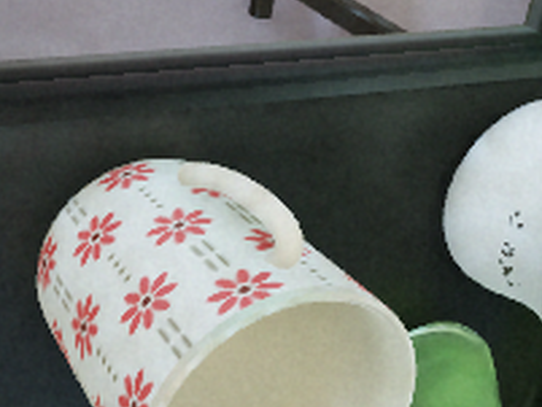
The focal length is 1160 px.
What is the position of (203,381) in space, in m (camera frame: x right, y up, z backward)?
(-0.022, -0.057, -0.371)

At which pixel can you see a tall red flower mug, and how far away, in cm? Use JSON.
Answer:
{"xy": [176, 327], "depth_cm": 28.6}

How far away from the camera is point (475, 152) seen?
40.9 cm

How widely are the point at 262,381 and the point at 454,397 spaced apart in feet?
0.447

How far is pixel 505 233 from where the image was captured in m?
0.398

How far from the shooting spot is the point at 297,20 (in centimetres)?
60.9

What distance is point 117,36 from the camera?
547mm

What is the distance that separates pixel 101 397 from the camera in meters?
0.307

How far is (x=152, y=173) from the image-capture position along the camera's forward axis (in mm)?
342

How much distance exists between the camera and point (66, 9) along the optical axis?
57.1cm

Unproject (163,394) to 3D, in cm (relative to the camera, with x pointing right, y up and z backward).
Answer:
(-2.6, -4.6, -27.9)

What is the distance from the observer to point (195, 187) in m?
0.333
